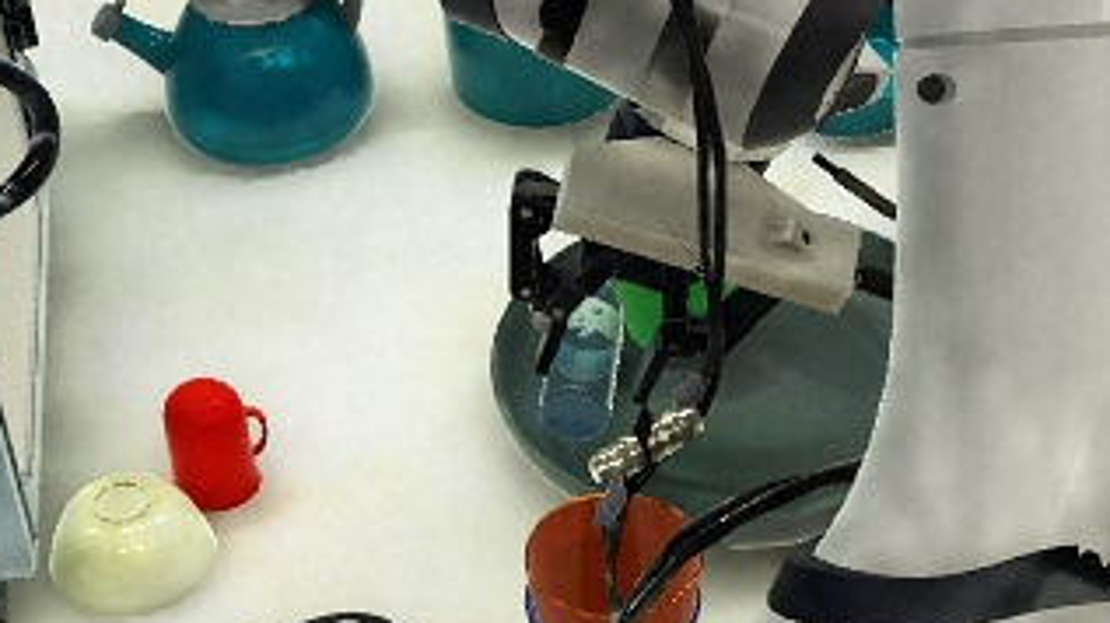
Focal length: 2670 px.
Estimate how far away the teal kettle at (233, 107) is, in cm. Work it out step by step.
Physical span ≈ 7.5 cm
Edge pixels: (232, 28), (234, 164)
Apparent span = √((234 - 232)² + (164 - 28)²) = 136 px
Depth = focal length × physical span / apparent span = 2670 × 7.5 / 136 = 147.2 cm
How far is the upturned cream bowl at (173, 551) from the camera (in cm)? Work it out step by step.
Physical span ≈ 7.7 cm
Edge pixels: (52, 544), (217, 544)
Apparent span = 217 - 52 = 165 px
Depth = focal length × physical span / apparent span = 2670 × 7.7 / 165 = 124.6 cm
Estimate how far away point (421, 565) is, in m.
1.304
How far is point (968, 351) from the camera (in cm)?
62.3
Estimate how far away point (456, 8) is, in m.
1.069
